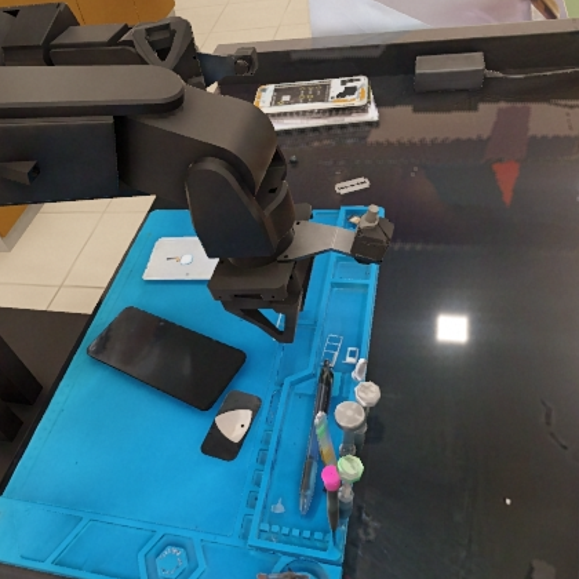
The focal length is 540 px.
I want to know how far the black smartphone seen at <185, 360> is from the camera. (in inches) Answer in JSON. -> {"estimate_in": 20}
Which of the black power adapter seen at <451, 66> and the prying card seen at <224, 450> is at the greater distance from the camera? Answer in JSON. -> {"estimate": "black power adapter"}
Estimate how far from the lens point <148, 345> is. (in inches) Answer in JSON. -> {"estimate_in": 21}
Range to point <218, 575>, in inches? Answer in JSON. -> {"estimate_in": 15}
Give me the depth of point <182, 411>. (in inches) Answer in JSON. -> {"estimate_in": 19}
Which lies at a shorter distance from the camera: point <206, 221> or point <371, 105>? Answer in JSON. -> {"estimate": "point <206, 221>"}
